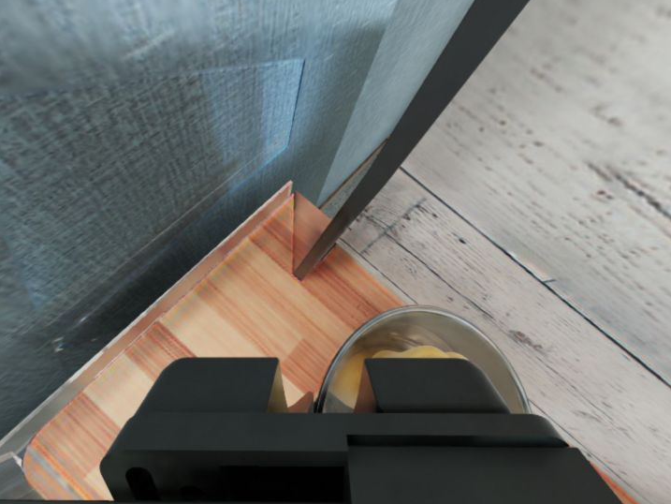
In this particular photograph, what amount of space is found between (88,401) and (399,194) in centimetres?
24.0

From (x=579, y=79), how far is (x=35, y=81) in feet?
0.615

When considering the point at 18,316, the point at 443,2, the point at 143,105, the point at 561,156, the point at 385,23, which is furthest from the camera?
the point at 443,2

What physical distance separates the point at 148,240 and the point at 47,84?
0.151 meters

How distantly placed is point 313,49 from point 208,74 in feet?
0.390

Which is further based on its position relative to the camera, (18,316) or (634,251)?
(18,316)

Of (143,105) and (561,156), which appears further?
(143,105)

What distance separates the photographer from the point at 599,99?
87mm

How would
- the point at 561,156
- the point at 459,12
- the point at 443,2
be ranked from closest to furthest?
the point at 561,156
the point at 443,2
the point at 459,12

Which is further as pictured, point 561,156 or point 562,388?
point 562,388

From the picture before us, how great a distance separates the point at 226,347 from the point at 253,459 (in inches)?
7.69

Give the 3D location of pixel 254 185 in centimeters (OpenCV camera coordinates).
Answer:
(-10.4, -8.2, 34.4)

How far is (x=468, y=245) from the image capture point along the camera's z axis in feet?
0.525

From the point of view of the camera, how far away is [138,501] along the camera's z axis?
3.4cm

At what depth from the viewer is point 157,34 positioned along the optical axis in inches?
5.09

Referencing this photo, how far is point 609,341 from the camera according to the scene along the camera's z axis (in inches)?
5.87

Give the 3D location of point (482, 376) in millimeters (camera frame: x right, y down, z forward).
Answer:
(23, 20, 48)

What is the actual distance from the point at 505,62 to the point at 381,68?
0.412 metres

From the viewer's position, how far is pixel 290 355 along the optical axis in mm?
220

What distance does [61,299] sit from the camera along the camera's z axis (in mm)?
195

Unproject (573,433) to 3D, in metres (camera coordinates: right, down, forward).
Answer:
(0.181, 0.140, 0.239)

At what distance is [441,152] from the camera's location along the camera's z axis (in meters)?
0.128

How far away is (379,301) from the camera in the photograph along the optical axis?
0.252m
